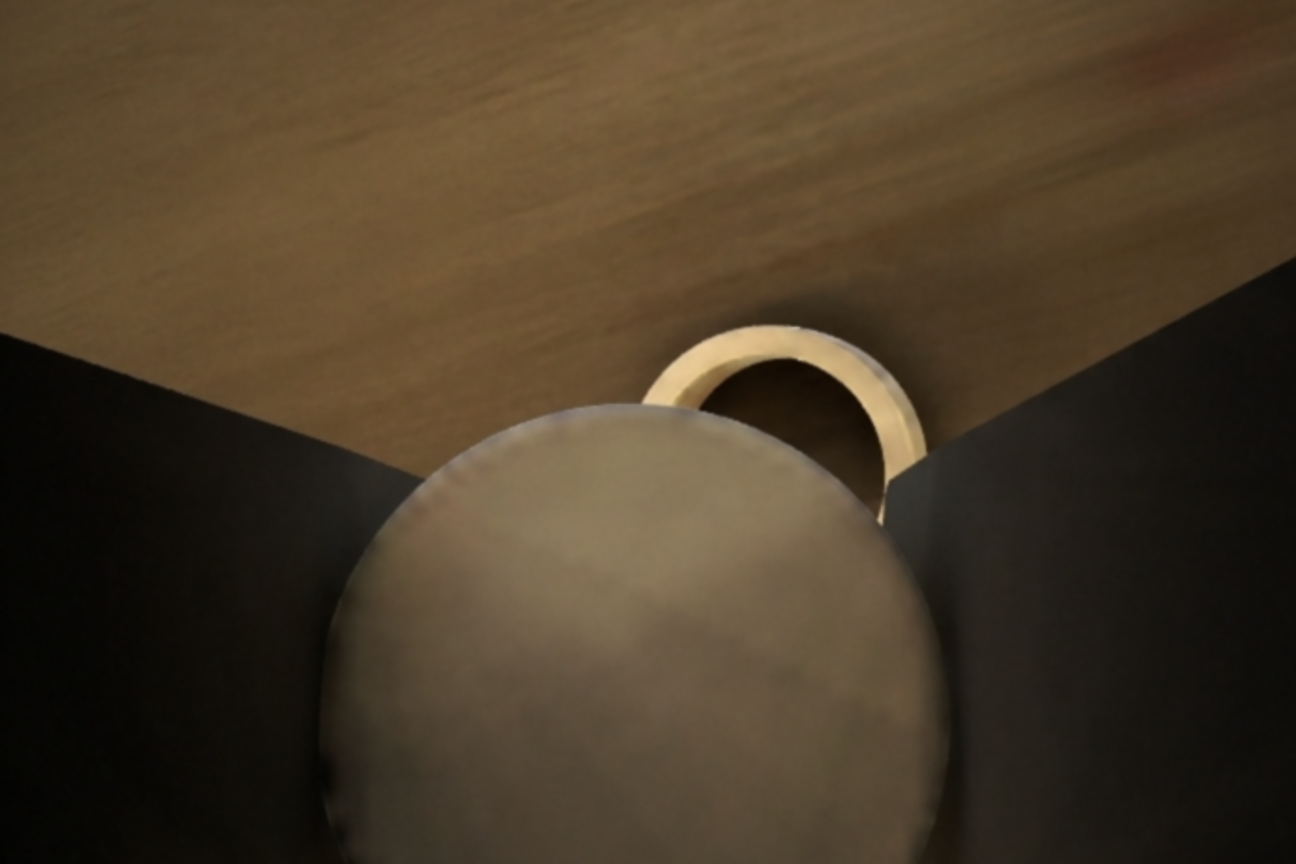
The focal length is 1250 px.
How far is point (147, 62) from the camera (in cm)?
21.4
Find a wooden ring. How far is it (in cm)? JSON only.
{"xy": [863, 372], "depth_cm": 16.5}
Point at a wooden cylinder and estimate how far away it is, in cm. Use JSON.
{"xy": [710, 596], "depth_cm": 5.7}
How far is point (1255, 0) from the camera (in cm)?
16.6
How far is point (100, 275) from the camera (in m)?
0.216
